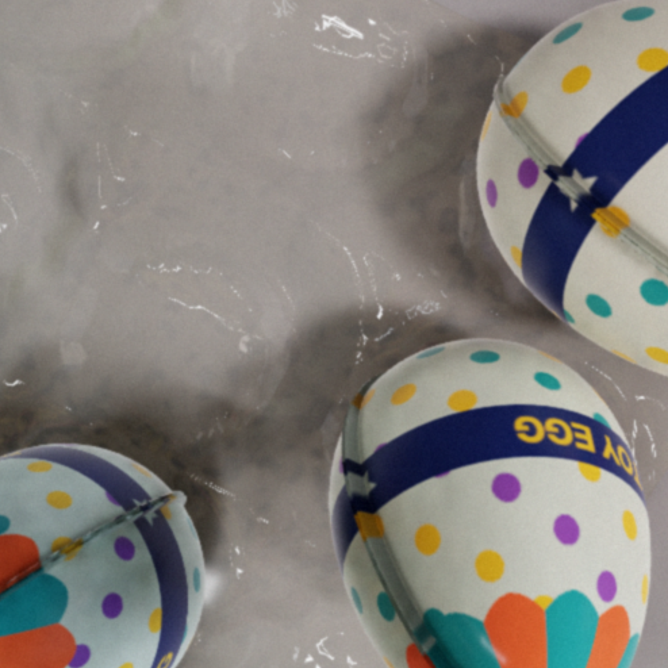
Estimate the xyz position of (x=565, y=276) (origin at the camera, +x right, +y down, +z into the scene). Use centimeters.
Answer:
(3.3, -0.8, 15.5)

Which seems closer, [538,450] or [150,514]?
[538,450]

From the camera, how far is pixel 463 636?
0.453 ft

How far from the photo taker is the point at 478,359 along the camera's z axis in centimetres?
16.1

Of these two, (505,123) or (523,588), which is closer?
(523,588)

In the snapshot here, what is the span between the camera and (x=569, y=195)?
14.6 centimetres

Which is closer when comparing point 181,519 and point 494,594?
point 494,594

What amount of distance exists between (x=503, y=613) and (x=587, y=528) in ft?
0.055

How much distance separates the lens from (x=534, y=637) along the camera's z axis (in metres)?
0.136

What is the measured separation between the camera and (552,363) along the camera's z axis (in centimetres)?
16.4

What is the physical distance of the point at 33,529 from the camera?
154mm

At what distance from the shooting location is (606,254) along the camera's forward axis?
0.484 ft

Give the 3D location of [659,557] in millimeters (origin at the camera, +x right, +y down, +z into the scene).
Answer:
(62, 43, 203)

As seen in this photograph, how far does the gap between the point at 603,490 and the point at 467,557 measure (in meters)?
0.022

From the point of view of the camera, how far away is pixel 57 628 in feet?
0.488

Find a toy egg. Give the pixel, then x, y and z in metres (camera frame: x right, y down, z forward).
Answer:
(510, 517), at (0.024, 0.025, 0.141)
